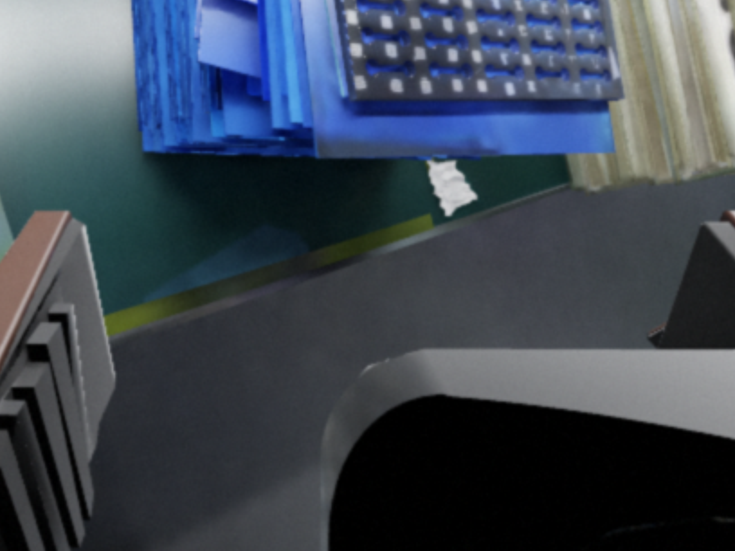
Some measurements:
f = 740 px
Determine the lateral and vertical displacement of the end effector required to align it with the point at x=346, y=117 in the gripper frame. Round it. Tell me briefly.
You'd move 3 centimetres right and 15 centimetres down.

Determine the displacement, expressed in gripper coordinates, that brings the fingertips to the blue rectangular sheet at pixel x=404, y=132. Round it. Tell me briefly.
It's 7 centimetres right, 18 centimetres down and 40 centimetres forward.

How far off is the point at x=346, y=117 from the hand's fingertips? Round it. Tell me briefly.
The fingertips are 41 centimetres from the point at x=346, y=117.

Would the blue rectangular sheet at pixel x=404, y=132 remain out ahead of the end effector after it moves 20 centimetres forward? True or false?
true

